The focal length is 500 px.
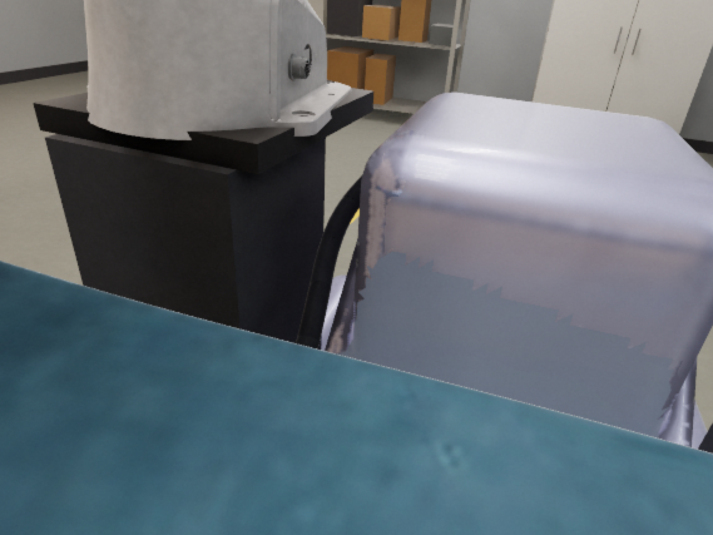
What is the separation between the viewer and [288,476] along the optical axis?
0.391 feet

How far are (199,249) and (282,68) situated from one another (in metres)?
0.133

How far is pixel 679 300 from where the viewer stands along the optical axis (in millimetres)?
244

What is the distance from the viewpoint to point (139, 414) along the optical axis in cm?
13.4

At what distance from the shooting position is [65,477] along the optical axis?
117mm

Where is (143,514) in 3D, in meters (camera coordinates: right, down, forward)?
(-0.046, 0.053, 0.110)

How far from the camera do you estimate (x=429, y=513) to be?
112 millimetres

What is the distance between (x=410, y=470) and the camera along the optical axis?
12.2 centimetres

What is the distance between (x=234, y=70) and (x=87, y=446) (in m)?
0.244

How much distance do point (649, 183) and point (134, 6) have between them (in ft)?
0.960

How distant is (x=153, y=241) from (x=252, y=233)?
0.068 metres

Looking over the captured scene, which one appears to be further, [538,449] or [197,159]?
[197,159]

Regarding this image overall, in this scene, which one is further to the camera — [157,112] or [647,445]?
[157,112]

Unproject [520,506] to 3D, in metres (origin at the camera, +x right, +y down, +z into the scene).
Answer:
(0.038, 0.056, 0.114)

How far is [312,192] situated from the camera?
419 millimetres

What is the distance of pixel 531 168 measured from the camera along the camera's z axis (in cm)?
25.3

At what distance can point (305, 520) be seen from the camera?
0.360 ft

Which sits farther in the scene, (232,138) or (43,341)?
(232,138)

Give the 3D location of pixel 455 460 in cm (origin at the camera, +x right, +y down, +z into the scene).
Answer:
(2.5, 4.9, 12.5)

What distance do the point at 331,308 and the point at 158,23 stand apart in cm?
52.4

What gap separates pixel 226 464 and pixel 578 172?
0.705 ft

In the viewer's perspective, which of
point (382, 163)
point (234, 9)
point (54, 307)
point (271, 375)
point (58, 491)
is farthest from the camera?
point (234, 9)

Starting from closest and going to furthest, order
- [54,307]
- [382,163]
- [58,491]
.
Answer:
1. [58,491]
2. [54,307]
3. [382,163]
